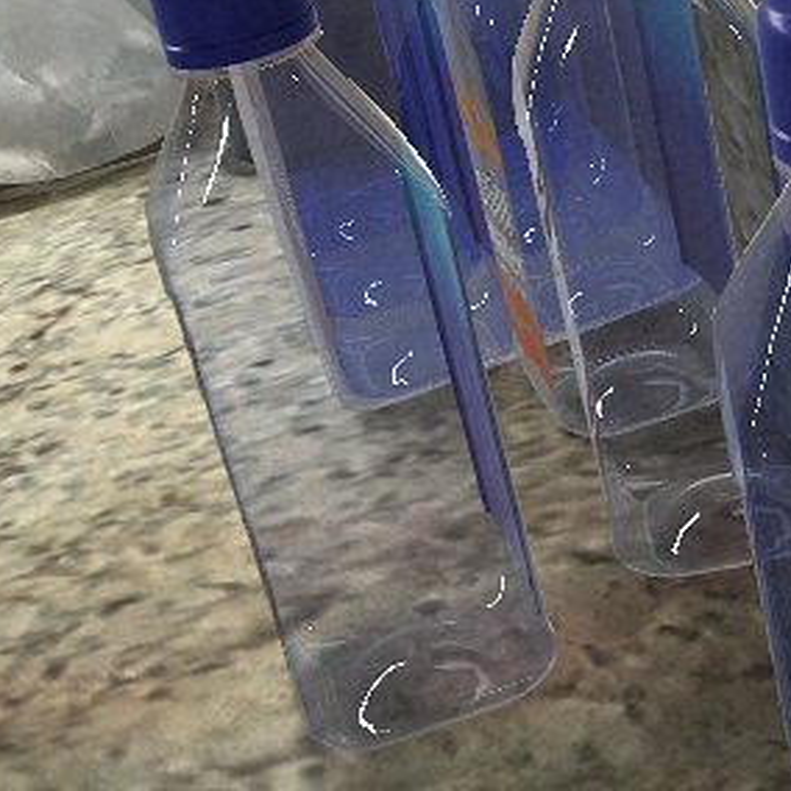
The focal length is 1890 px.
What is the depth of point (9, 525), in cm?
55.8
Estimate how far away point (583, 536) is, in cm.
48.6
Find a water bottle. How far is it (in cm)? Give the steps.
Location: (293, 265)
Edge pixels: (195, 367), (465, 280)
Size in pixels = √((465 - 195)² + (367 - 280)²) = 284 px
Real size ≈ 5.7 cm
Distance = focal length × real size / size in pixels = 1890 × 5.7 / 284 = 37.9 cm
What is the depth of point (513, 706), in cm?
42.8
